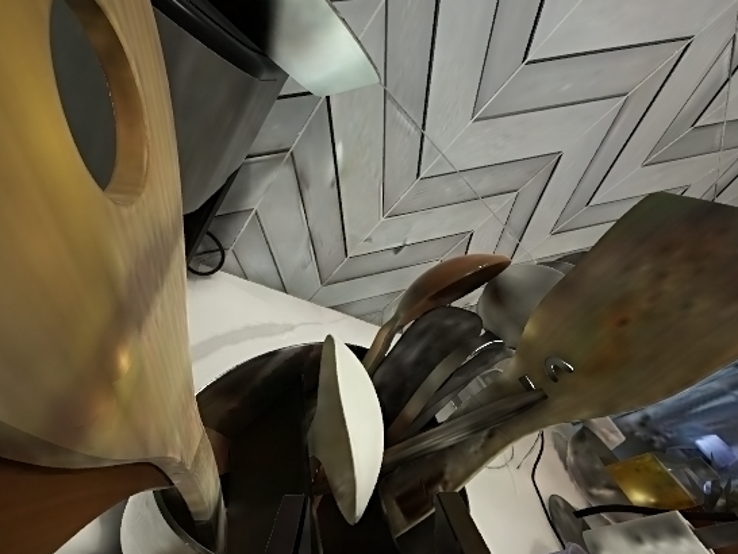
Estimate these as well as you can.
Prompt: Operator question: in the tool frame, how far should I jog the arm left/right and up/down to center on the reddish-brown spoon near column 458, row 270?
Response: right 4.7 centimetres, up 8.8 centimetres

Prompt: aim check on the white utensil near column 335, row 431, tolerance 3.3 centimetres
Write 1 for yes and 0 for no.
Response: 1

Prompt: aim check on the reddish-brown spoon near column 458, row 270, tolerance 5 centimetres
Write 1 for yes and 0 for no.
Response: 0

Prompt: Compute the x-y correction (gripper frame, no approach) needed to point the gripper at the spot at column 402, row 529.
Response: right 2.2 centimetres, down 6.2 centimetres

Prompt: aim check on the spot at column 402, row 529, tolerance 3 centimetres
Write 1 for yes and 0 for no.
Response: 0

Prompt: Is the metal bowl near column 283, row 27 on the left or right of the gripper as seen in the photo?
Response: left

